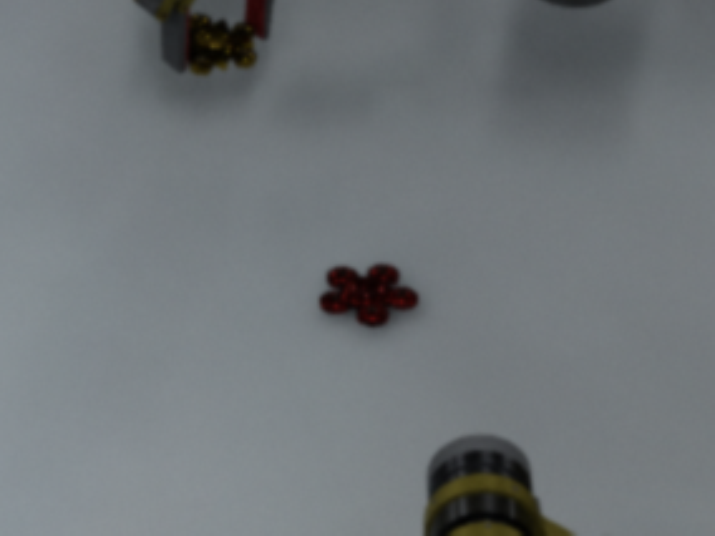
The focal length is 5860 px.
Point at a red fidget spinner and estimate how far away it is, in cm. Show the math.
Location: (368, 290)
Opposite edges: (322, 295), (417, 295)
Apparent size = 417 - 322 = 95 px
True size ≈ 7.1 cm
Depth = focal length × true size / apparent size = 5860 × 7.1 / 95 = 438.0 cm
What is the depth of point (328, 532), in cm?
414.5
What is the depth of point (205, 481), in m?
4.183
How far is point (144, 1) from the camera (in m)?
4.427
